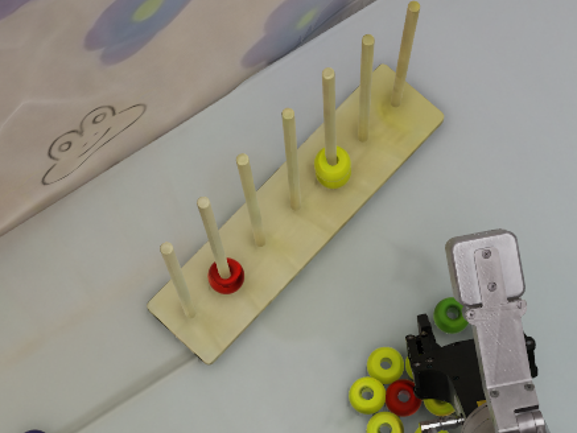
What's the distance to the wooden bead post stand located at 260,242 from the camera position, in mm? 1078 mm
nearer the camera? the surface at 470,432 or the surface at 399,67 the surface at 470,432
In the actual world, the wooden bead post stand located at 260,242 is how far from the surface at 399,67, in mm? 172 mm
How far back from the lens is the surface at 390,148, in mm? 1111 mm
How far into the scene is the surface at 214,346, counting from the camera, in mm? 1072 mm
Based on this photo, what's the distance between the surface at 214,346 and the surface at 366,107, in mm? 217 mm
how far away is the surface at 214,277 from the camera in this shot
In mm, please. 1067 mm
